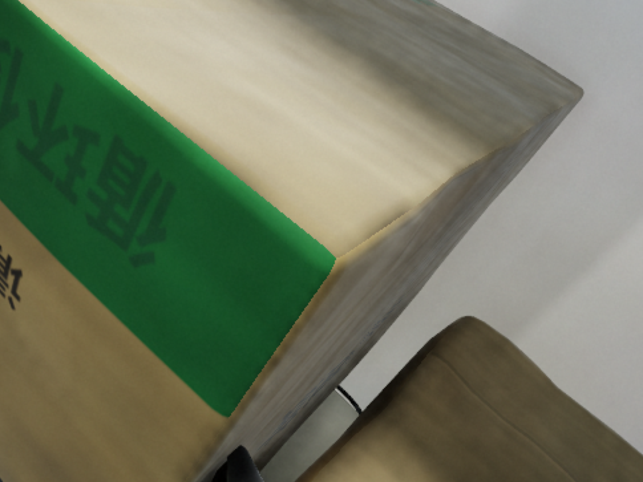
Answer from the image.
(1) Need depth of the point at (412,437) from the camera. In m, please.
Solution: about 0.182 m
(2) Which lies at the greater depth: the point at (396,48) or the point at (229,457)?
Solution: the point at (396,48)
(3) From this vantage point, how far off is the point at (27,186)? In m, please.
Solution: about 0.072 m
